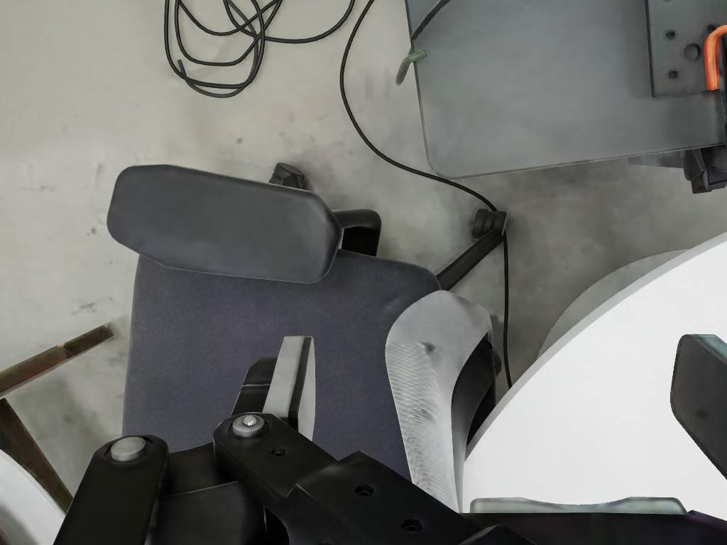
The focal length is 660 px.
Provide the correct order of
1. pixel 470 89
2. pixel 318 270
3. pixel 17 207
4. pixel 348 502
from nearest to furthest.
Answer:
pixel 348 502 → pixel 470 89 → pixel 318 270 → pixel 17 207

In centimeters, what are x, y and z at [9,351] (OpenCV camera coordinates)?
(-78.7, 17.6, 146.6)

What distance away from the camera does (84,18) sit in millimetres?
1303

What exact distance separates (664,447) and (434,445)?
0.22 m

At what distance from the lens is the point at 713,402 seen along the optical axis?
0.455ft

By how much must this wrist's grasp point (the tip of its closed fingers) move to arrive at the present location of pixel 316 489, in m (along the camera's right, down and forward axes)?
(-0.037, 0.010, -0.080)

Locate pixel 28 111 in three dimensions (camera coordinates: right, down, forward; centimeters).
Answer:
(-69.0, -33.3, 135.8)

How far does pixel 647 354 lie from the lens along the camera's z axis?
1.626 ft

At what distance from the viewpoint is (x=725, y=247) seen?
0.47 m

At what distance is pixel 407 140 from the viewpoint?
1.23 m

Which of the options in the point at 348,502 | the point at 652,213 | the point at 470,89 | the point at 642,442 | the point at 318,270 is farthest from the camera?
the point at 652,213

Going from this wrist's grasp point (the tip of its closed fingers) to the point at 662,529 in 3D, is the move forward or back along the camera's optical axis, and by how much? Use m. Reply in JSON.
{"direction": "back", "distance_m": 0.079}

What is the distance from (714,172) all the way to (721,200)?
2.521ft

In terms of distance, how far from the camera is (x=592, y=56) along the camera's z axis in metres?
0.46

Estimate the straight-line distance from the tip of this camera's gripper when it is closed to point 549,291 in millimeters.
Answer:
1109

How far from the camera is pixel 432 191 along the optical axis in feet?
4.07

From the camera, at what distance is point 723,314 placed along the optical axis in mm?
481

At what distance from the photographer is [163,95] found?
1301 mm

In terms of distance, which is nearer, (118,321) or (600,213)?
(600,213)

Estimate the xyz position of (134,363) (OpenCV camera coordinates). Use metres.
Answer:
(-0.312, 0.124, 0.899)

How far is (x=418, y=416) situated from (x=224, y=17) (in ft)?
3.43

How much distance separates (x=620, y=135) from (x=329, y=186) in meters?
0.85

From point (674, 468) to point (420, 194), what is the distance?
80.6 cm

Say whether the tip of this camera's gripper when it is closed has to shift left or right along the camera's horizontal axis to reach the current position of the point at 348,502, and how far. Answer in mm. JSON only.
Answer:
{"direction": "left", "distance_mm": 33}

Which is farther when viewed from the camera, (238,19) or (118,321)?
(118,321)
